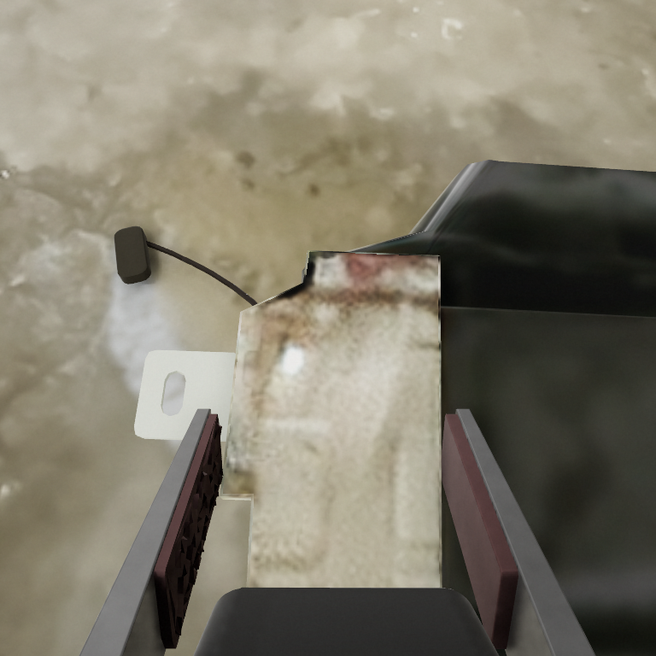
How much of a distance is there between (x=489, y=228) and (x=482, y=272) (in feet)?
0.058

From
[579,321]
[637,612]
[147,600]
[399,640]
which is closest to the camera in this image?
[399,640]

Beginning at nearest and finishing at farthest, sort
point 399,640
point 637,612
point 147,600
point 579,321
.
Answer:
point 399,640 < point 147,600 < point 637,612 < point 579,321

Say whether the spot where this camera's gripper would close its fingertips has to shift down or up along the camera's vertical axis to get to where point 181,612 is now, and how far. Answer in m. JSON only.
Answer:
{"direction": "down", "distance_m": 0.024}

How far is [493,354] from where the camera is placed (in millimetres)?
173

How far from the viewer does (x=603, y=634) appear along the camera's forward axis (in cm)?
15.2

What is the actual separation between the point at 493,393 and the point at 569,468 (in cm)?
2.8

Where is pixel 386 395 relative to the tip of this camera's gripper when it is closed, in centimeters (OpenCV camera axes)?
(1.5, -1.2, 0.7)

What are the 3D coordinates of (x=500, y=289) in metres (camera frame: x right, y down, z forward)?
(0.056, -0.013, 0.190)

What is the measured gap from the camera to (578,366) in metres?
0.172

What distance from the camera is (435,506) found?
0.502 ft

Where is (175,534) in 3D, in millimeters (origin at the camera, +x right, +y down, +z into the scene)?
(-29, 39, 111)

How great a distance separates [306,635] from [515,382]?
137mm

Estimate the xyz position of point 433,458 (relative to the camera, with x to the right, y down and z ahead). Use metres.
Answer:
(0.028, 0.035, 0.157)

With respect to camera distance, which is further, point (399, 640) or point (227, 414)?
point (227, 414)

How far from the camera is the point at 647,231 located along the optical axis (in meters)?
0.202

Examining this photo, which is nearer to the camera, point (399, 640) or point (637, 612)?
point (399, 640)

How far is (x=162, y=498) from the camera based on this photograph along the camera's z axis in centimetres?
12.0

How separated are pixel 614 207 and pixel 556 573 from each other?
125mm

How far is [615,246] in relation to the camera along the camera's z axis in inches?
7.78

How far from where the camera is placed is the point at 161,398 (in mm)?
174

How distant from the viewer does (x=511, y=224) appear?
0.653ft

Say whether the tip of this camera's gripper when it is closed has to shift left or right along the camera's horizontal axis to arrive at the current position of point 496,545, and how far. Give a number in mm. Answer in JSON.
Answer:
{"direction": "right", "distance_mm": 30}

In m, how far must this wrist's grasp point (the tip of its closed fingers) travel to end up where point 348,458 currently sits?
0.006

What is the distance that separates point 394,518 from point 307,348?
5.1 cm

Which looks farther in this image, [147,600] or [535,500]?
[535,500]
